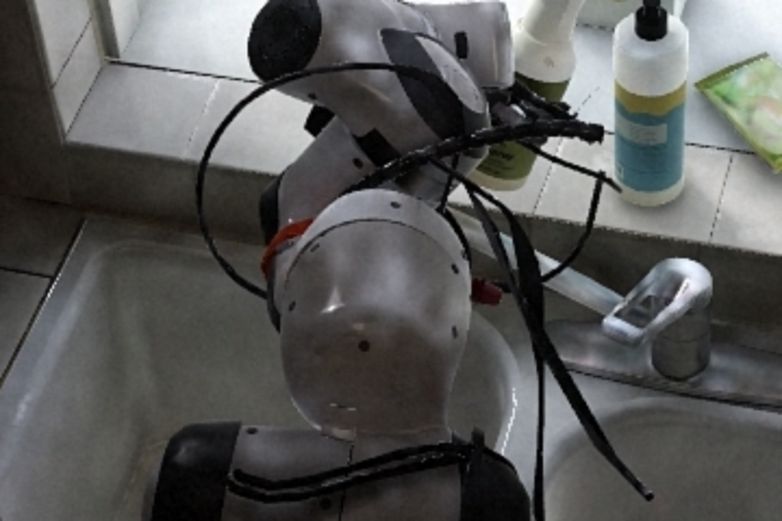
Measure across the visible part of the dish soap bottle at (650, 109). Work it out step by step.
Physical size: about 5.8 cm
Edges: (615, 109), (686, 109)
Size in the image = 686 - 615 = 71 px
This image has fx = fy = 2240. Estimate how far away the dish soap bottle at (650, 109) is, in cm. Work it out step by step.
Depth = focal length * physical size / size in the image = 2240 * 5.8 / 71 = 183.0 cm
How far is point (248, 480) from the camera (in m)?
1.17
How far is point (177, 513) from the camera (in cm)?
120.1
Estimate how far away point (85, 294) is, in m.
2.05
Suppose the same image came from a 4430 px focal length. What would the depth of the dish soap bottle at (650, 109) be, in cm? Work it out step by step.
Depth = focal length * physical size / size in the image = 4430 * 5.8 / 71 = 361.9 cm
